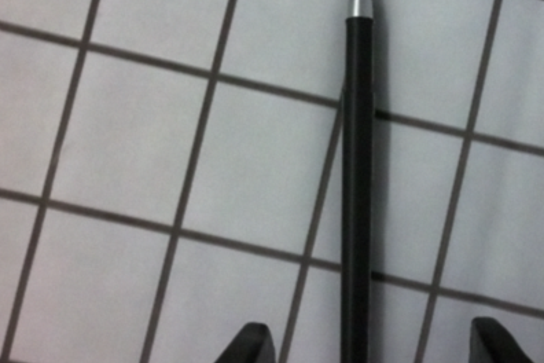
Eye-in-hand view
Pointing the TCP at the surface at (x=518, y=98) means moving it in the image up.
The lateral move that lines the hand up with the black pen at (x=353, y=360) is 3 mm to the left.
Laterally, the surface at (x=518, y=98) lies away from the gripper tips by 47 mm to the right.
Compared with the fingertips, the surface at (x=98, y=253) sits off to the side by 77 mm to the left.
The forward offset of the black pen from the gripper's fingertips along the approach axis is 23 mm.
